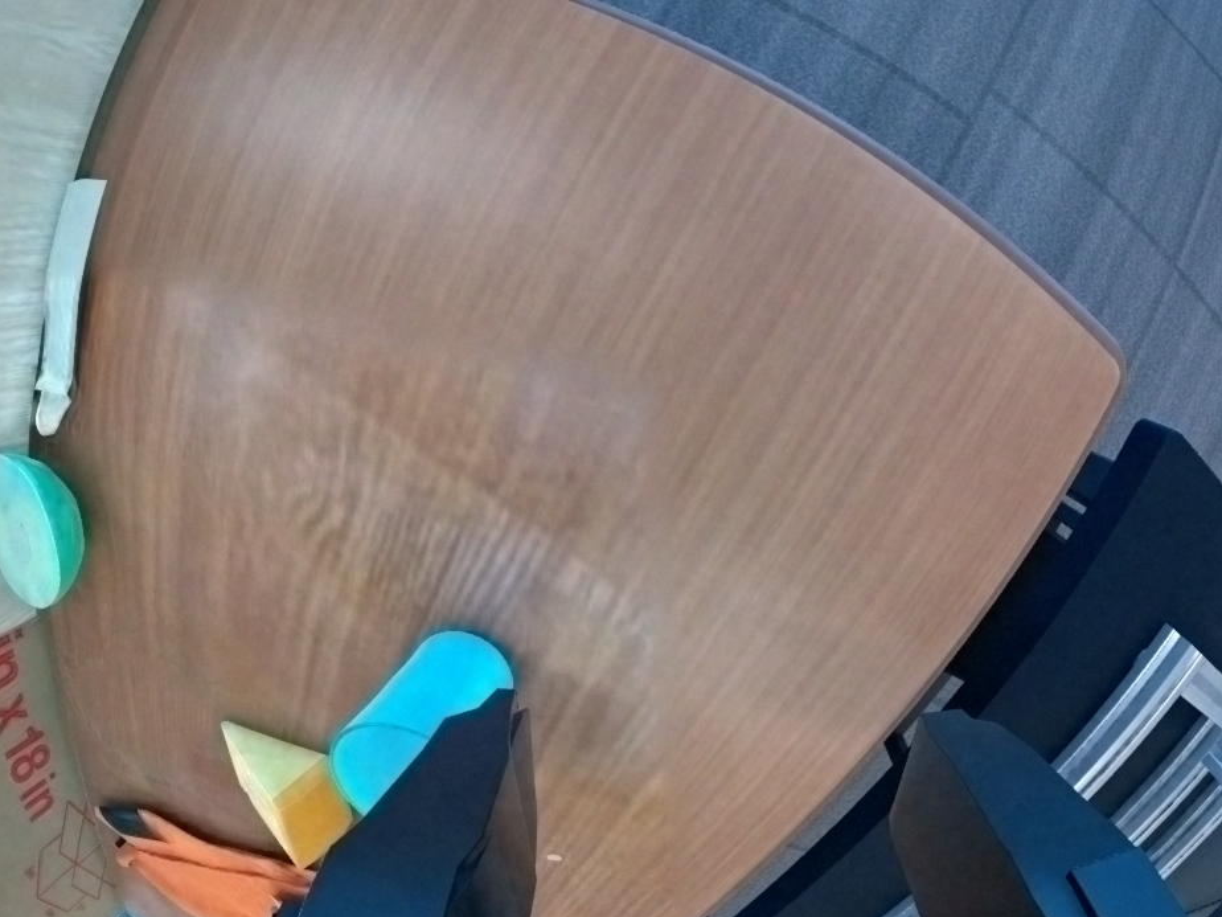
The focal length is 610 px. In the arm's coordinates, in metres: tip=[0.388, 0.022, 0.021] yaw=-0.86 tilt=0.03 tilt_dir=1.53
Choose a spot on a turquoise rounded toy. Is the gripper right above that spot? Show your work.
Turquoise rounded toy: pixel (19, 536)
Going straight down, the gripper lands at: (697, 529)
Gap right in the picture ≈ -0.247 m
Gap up in the picture ≈ 0.004 m
Picture right, in the arm's axes = (cos(yaw), sin(yaw)) = (cos(-0.86), sin(-0.86)) = (0.652, -0.758)
Picture up, in the arm's axes = (-sin(yaw), cos(yaw)) = (0.758, 0.652)
Move = gap right × picture right + gap up × picture up = -0.247 × (0.652, -0.758) + 0.004 × (0.758, 0.652) = (-0.158, 0.190) m
New position = tip + move = (0.388, 0.022) + (-0.158, 0.190) = (0.230, 0.212) m
Distance to move = √((-0.158)² + 0.190²) = 0.247 m
Lined up (within 0.02 m)? 0.247 ≥ 0.02, so no
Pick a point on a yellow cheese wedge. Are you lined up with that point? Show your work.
Yellow cheese wedge: pixel (308, 825)
Going straight down, the gripper lands at: (697, 529)
Gap right in the picture ≈ -0.140 m
Gap up in the picture ≈ -0.110 m
Picture right, in the arm's axes = (cos(yaw), sin(yaw)) = (cos(-0.86), sin(-0.86)) = (0.652, -0.758)
Picture up, in the arm's axes = (-sin(yaw), cos(yaw)) = (0.758, 0.652)
Move = gap right × picture right + gap up × picture up = -0.140 × (0.652, -0.758) + (-0.110) × (0.758, 0.652) = (-0.175, 0.034) m
New position = tip + move = (0.388, 0.022) + (-0.175, 0.034) = (0.213, 0.056) m
Distance to move = √((-0.175)² + 0.034²) = 0.178 m
Lined up (within 0.02 m)? 0.178 ≥ 0.02, so no
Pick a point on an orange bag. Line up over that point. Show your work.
Orange bag: pixel (244, 897)
Going straight down, the gripper lands at: (697, 529)
Gap right in the picture ≈ -0.237 m
Gap up in the picture ≈ -0.218 m
Picture right, in the arm's axes = (cos(yaw), sin(yaw)) = (cos(-0.86), sin(-0.86)) = (0.652, -0.758)
Picture up, in the arm's axes = (-sin(yaw), cos(yaw)) = (0.758, 0.652)
Move = gap right × picture right + gap up × picture up = -0.237 × (0.652, -0.758) + (-0.218) × (0.758, 0.652) = (-0.320, 0.038) m
New position = tip + move = (0.388, 0.022) + (-0.320, 0.038) = (0.068, 0.060) m
Distance to move = √((-0.320)² + 0.038²) = 0.322 m
Lined up before moving (within 0.02 m)? 0.322 ≥ 0.02, so no
